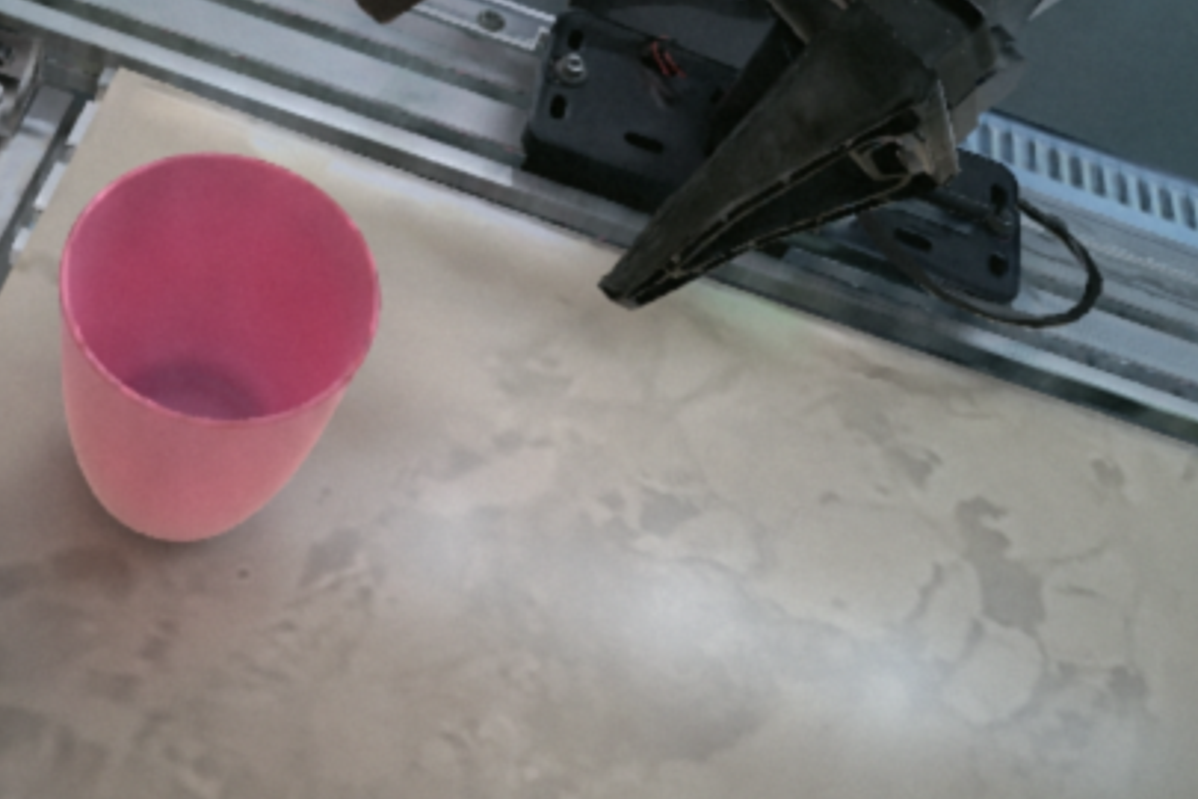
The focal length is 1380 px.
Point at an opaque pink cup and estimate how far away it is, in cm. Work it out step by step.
Pixel: (187, 273)
Endpoints: (220, 153), (220, 531)
Size in pixels = 531 - 153 = 378 px
Actual size ≈ 10.5 cm
Distance = focal length × actual size / size in pixels = 1380 × 10.5 / 378 = 38.3 cm
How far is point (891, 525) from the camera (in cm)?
47.8
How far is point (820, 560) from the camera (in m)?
0.463
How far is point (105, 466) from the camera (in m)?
0.362
